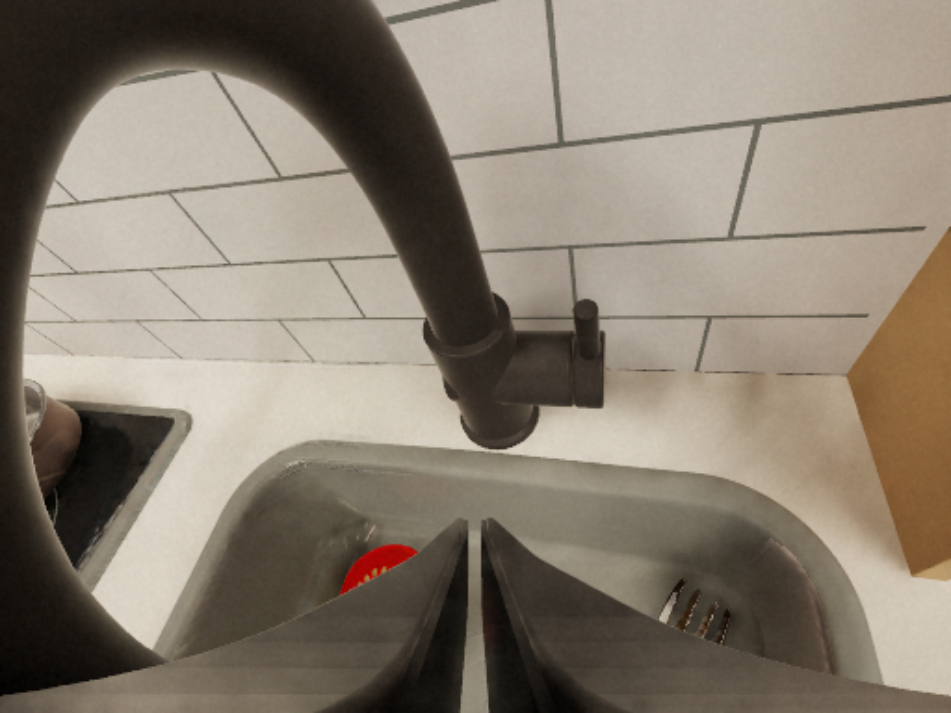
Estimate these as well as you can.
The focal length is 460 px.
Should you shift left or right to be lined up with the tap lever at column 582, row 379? I'm going with right.
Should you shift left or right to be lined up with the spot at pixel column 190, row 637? I'm going with left.
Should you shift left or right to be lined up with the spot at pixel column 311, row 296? I'm going with left.
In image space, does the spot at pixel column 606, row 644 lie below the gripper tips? Yes.
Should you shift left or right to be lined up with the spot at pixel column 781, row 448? I'm going with right.
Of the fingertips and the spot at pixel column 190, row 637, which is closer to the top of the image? The fingertips are closer to the top edge than the spot at pixel column 190, row 637.
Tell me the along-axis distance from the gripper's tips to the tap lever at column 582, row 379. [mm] 63mm in the pointing direction.
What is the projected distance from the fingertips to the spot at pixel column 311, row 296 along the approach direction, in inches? Looks like 5.1in.
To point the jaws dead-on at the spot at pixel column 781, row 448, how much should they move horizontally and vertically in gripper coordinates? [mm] The gripper should go 116mm to the right and 33mm down.
